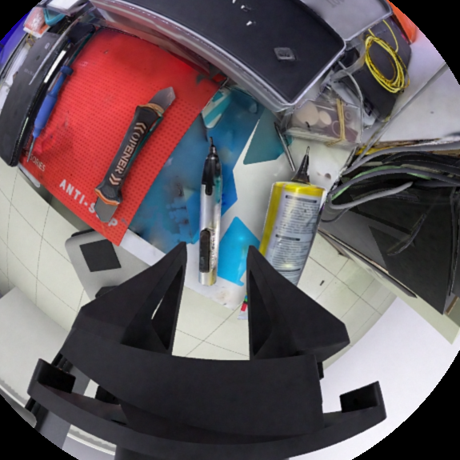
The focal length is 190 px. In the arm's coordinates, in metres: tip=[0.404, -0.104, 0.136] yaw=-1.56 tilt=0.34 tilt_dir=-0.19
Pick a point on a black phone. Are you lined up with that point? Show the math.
Black phone: at (12, 143)
Going straight down, the gripper lands at: (215, 229)
Offset right in the picture: about -0.240 m
Offset up in the picture: about 0.094 m
Picture right, in the arm's axes = (cos(yaw), sin(yaw)) = (cos(-1.56), sin(-1.56)) = (0.011, -1.000)
Picture up, in the arm's axes = (-sin(yaw), cos(yaw)) = (1.000, 0.011)
Move = offset right * picture right + offset up * picture up = -0.240 * (0.011, -1.000) + 0.094 * (1.000, 0.011) = (0.091, 0.241) m
New position = tip + move = (0.404, -0.104) + (0.091, 0.241) = (0.495, 0.137) m
Length of the move = sqrt(0.091^2 + 0.241^2) = 0.258 m
Lined up (within 0.02 m)? 0.258 >= 0.02, so no
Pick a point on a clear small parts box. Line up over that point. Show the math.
Clear small parts box: at (318, 126)
Going straight down, the gripper lands at: (215, 229)
Offset right in the picture: about 0.084 m
Offset up in the picture: about 0.095 m
Picture right, in the arm's axes = (cos(yaw), sin(yaw)) = (cos(-1.56), sin(-1.56)) = (0.011, -1.000)
Picture up, in the arm's axes = (-sin(yaw), cos(yaw)) = (1.000, 0.011)
Move = offset right * picture right + offset up * picture up = 0.084 * (0.011, -1.000) + 0.095 * (1.000, 0.011) = (0.096, -0.083) m
New position = tip + move = (0.404, -0.104) + (0.096, -0.083) = (0.500, -0.187) m
Length of the move = sqrt(0.096^2 + (-0.083)^2) = 0.127 m
Lined up already (within 0.02 m)? 0.127 >= 0.02, so no
